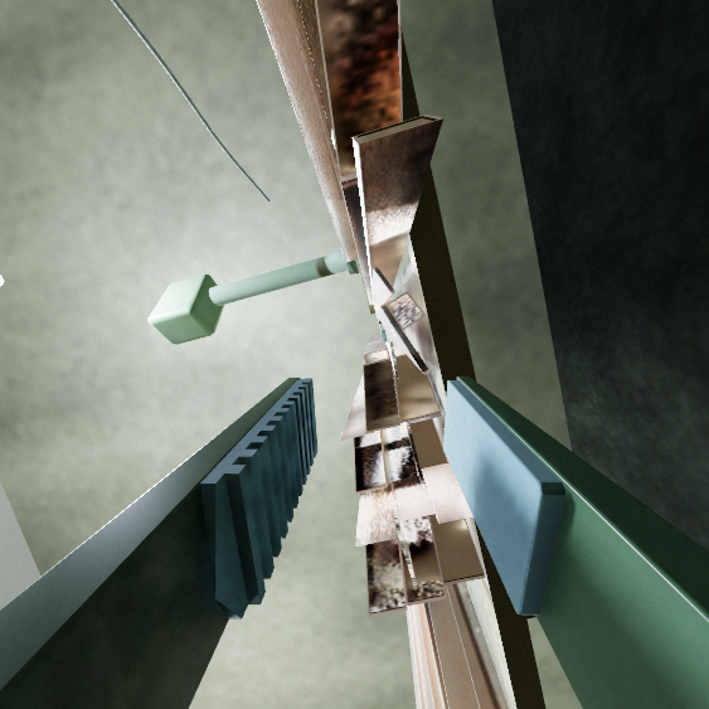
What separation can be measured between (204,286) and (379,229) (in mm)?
711

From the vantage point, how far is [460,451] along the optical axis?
0.063 m

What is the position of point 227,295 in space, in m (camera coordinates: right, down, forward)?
(-0.316, -0.141, 0.719)

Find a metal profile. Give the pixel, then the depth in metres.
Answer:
(409, 312), 0.152 metres

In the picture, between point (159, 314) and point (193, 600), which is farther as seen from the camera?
point (159, 314)

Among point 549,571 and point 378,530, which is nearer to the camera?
point 549,571

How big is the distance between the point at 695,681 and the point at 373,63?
0.419 feet

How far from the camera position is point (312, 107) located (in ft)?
0.771

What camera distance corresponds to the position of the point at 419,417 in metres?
0.171

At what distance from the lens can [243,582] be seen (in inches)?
1.56

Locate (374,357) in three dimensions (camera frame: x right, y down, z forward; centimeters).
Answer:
(1.8, 0.5, 21.0)

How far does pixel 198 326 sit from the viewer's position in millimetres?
672

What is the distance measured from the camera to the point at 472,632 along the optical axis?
8.90 inches

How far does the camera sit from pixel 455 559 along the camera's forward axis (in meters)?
0.158

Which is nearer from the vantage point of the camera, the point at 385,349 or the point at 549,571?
the point at 549,571

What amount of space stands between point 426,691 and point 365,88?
1.573 ft

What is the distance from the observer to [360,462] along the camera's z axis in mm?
202

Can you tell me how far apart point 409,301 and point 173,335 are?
0.703 metres
